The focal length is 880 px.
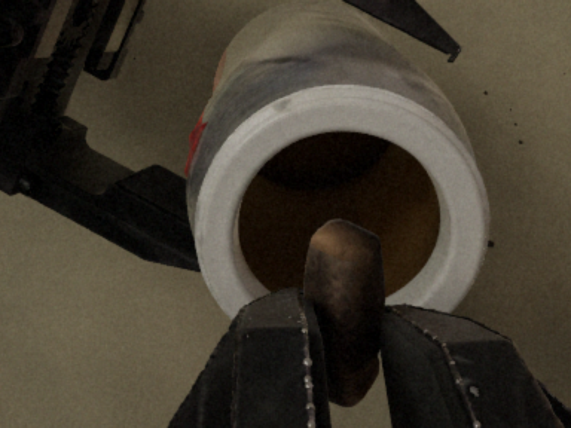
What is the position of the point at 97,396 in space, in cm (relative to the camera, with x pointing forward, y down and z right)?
(25.3, 5.3, -5.4)

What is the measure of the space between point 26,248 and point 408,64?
6.31 inches

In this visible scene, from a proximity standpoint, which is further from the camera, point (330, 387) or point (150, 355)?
point (150, 355)

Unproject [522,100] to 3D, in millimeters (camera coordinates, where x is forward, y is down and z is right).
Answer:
(287, -37, 77)

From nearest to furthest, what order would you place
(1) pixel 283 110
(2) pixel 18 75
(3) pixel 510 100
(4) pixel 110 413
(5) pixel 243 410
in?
1. (5) pixel 243 410
2. (1) pixel 283 110
3. (2) pixel 18 75
4. (4) pixel 110 413
5. (3) pixel 510 100

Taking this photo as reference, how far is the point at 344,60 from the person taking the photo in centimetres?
14.1

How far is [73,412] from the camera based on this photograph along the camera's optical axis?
0.25 m

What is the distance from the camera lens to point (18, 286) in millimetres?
265

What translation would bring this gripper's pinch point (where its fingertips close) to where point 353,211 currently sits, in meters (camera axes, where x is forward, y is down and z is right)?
(0.105, -0.015, 0.010)

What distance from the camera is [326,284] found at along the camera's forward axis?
0.321 ft

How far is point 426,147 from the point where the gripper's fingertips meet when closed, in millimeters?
35

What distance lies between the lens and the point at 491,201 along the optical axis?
0.27 meters

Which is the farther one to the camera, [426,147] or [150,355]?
[150,355]

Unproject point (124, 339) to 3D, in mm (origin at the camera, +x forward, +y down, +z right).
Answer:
(259, 37, -48)

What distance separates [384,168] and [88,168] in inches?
2.95

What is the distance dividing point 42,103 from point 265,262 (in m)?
0.07

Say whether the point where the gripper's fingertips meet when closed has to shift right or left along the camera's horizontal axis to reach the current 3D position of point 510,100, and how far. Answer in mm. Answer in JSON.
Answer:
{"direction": "right", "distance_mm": 67}

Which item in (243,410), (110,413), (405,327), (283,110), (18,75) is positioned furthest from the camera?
(110,413)

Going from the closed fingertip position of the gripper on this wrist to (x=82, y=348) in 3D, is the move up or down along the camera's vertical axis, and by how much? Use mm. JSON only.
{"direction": "down", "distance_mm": 25}

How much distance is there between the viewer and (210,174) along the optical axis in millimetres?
131

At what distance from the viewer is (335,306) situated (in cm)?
9.9

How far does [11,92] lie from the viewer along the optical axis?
0.17 meters

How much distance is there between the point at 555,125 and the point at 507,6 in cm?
4.7

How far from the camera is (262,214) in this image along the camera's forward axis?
20.6 centimetres

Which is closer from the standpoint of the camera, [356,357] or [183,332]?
[356,357]

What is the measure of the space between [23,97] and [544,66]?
17.9cm

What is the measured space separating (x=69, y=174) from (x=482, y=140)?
14.4cm
